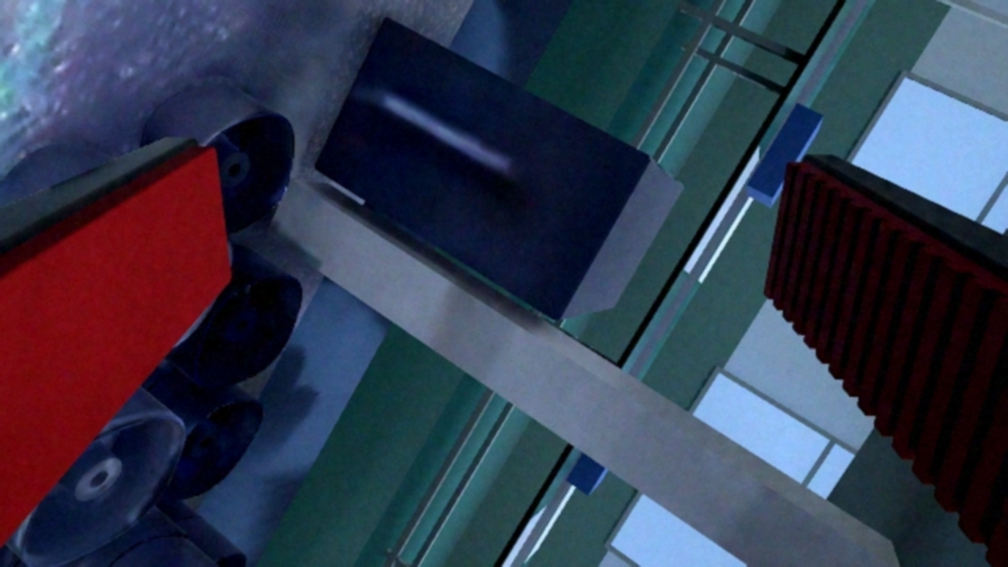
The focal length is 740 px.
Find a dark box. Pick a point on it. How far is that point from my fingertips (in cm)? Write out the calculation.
Where the fingertips would meet: pixel (500, 198), depth: about 12.4 cm
Dark box: pixel (432, 104), depth: about 53.6 cm
Ahead = object depth - fingertip depth = 53.6 - 12.4 = 41.2 cm
Right of the fingertips: about -5.1 cm
Down from the fingertips: about -11.6 cm
Total distance = sqrt(ahead^2 + right^2 + down^2) = sqrt(41.2^2 + (-5.1)^2 + (-11.6)^2) = 43.1 cm
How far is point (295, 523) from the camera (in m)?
0.953
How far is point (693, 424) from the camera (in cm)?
48.5
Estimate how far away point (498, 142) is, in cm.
51.8
